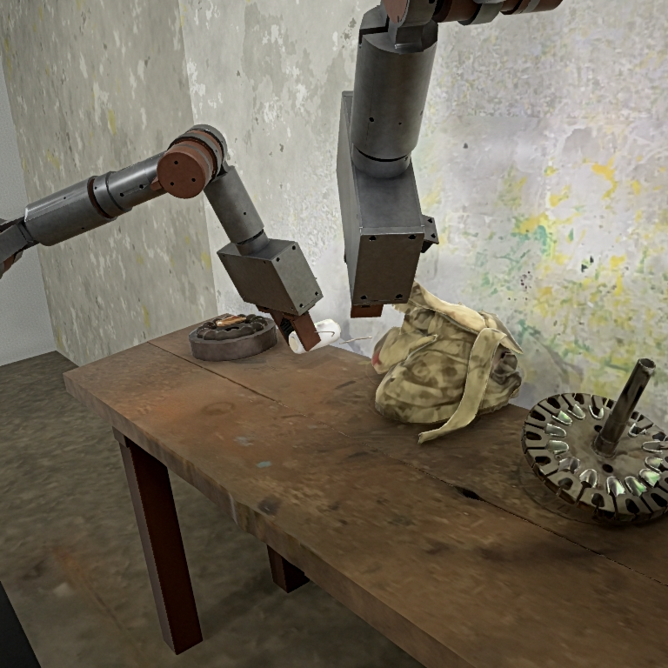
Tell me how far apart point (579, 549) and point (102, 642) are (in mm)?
972

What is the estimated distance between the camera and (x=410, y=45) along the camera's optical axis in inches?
16.80

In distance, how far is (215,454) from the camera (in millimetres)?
812

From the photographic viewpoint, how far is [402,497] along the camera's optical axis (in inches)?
26.60

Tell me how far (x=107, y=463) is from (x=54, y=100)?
1.192 metres

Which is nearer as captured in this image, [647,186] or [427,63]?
[427,63]

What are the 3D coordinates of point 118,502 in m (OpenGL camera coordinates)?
(-0.509, -0.398, -1.727)

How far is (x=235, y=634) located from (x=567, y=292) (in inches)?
31.65

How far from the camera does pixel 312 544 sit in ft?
2.029

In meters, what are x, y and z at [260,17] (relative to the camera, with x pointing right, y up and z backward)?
(-0.126, 0.540, -1.247)

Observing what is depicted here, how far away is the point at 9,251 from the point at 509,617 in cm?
71.2

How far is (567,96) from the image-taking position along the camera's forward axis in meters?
0.787

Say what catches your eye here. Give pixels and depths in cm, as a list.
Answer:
- large slotted grey disc (606, 446): 62.3 cm

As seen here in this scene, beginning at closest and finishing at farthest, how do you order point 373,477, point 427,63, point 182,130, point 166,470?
point 427,63 < point 373,477 < point 166,470 < point 182,130

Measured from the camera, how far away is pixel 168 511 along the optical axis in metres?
1.140

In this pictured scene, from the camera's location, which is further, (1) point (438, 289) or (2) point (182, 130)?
(2) point (182, 130)

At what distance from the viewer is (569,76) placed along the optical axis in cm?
78.0

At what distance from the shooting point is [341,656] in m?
1.150
